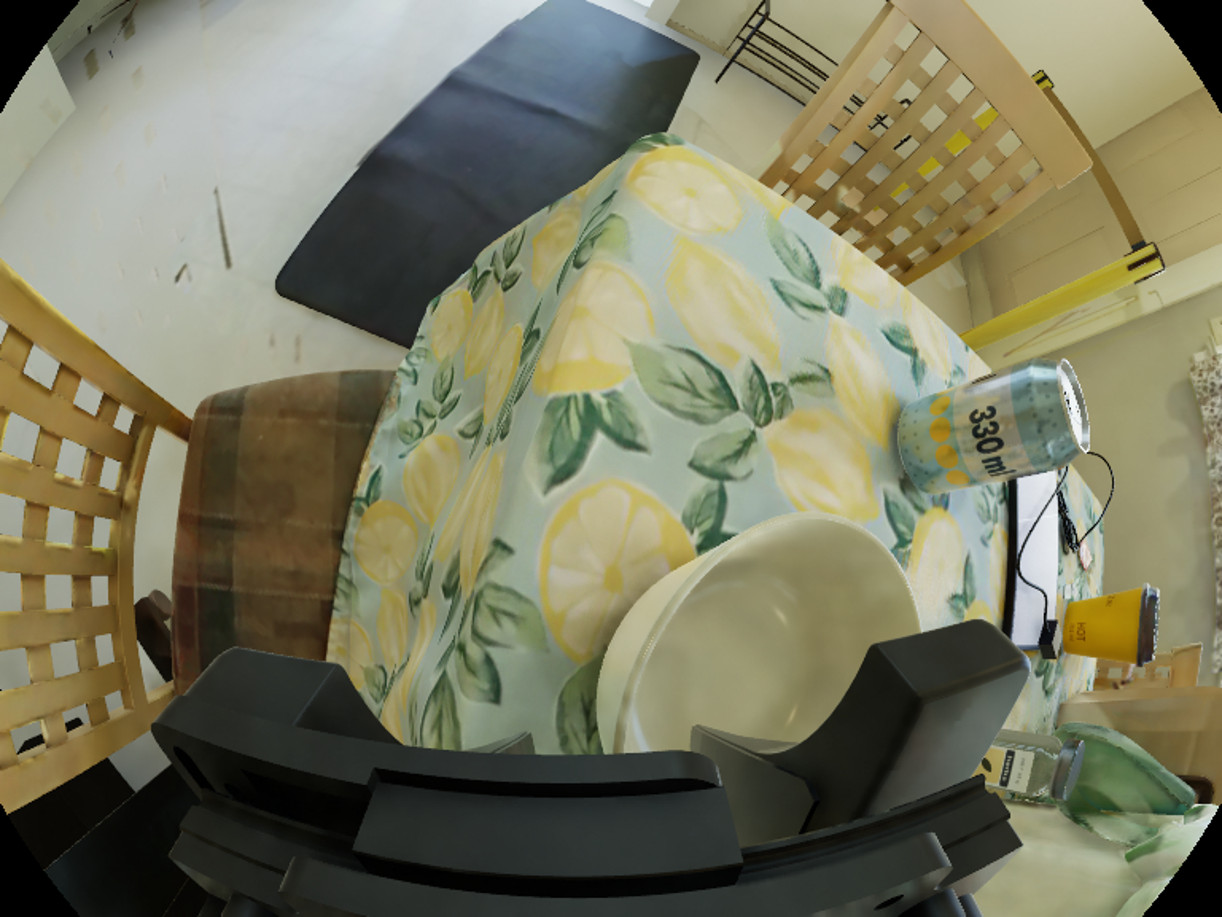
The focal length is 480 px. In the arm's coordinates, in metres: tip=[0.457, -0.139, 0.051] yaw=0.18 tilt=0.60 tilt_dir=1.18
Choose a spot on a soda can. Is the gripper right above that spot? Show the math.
Soda can: at (1046, 425)
Going straight down, the gripper lands at: (601, 731)
Gap right in the picture ≈ 0.221 m
Gap up in the picture ≈ 0.103 m
Picture right, in the arm's axes = (cos(yaw), sin(yaw)) = (cos(0.18), sin(0.18)) = (0.984, 0.179)
Picture up, in the arm's axes = (-sin(yaw), cos(yaw)) = (-0.179, 0.984)
Move = gap right × picture right + gap up × picture up = 0.221 × (0.984, 0.179) + 0.103 × (-0.179, 0.984) = (0.199, 0.141) m
Goal = tip + move = (0.457, -0.139) + (0.199, 0.141) = (0.656, 0.002) m
Length of the move = √(0.199² + 0.141²) = 0.244 m
Lined up (within 0.02 m)? 0.244 ≥ 0.02, so no
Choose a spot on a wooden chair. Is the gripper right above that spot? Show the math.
Wooden chair: at (282, 443)
Going straight down, the gripper lands at: (601, 731)
Gap right in the picture ≈ -0.212 m
Gap up in the picture ≈ 0.169 m
Picture right, in the arm's axes = (cos(yaw), sin(yaw)) = (cos(0.18), sin(0.18)) = (0.984, 0.179)
Picture up, in the arm's axes = (-sin(yaw), cos(yaw)) = (-0.179, 0.984)
Move = gap right × picture right + gap up × picture up = -0.212 × (0.984, 0.179) + 0.169 × (-0.179, 0.984) = (-0.239, 0.128) m
Goal = tip + move = (0.457, -0.139) + (-0.239, 0.128) = (0.218, -0.011) m
Length of the move = √((-0.239)² + 0.128²) = 0.271 m
Lined up (within 0.02 m)? 0.271 ≥ 0.02, so no
